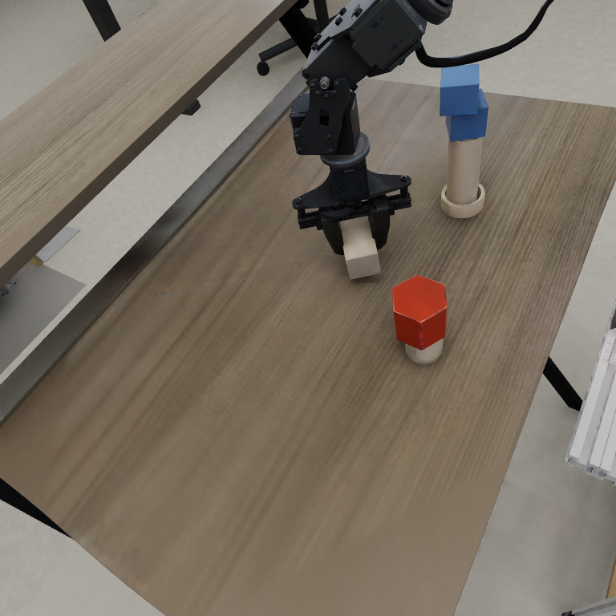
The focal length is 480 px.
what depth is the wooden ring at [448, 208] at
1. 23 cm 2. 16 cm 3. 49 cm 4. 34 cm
3.
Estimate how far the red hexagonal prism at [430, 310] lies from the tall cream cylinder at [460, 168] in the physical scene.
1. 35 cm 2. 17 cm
2.
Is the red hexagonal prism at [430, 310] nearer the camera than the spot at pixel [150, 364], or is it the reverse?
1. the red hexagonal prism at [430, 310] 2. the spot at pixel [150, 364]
1.
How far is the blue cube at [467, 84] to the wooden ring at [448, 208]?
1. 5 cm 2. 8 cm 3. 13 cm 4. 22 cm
3.
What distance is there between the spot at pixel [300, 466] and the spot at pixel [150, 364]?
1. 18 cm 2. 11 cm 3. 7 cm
1.
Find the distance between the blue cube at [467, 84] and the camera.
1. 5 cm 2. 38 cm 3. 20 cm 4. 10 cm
2.
